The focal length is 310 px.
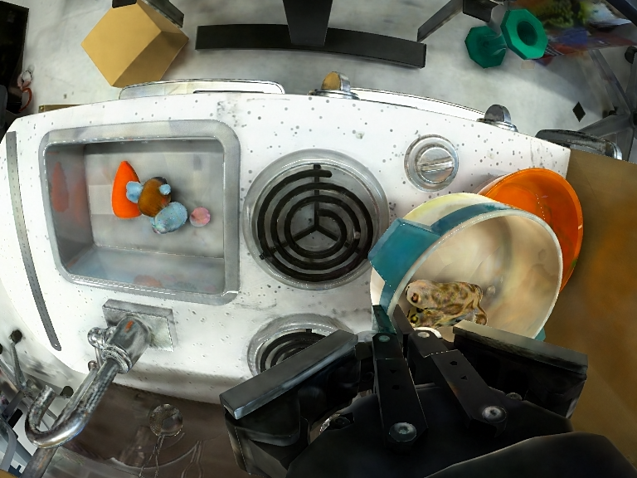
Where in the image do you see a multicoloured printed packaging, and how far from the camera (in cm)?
(575,41), 48.6 cm

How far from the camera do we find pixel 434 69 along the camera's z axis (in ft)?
2.375

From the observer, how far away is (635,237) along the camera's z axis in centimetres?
17.1

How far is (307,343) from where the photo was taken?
31.0 centimetres

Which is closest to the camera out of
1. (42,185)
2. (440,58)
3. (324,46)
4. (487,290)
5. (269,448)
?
(269,448)

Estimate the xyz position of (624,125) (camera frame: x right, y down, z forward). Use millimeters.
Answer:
(1043, -385, 622)

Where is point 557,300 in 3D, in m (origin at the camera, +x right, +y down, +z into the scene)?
(0.274, 0.071, 0.274)

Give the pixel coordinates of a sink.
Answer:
(154,265)

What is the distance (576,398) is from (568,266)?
0.243m

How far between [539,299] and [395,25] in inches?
31.60

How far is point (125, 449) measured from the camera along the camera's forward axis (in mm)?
267

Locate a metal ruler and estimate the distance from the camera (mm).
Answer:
(18, 212), 260 mm

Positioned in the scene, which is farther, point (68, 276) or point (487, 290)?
point (68, 276)

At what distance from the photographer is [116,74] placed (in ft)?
1.766

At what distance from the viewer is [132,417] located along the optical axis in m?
0.314

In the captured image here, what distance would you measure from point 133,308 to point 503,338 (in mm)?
347

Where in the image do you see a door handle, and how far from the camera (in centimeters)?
(547,135), 34.1 centimeters

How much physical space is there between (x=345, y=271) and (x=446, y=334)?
0.107 m

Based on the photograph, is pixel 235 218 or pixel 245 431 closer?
pixel 245 431

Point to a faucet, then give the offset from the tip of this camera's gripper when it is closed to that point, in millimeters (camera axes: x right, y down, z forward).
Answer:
(39, 410), offset (-315, 127, 17)

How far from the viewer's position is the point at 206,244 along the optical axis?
356 mm

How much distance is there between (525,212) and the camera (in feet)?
0.434
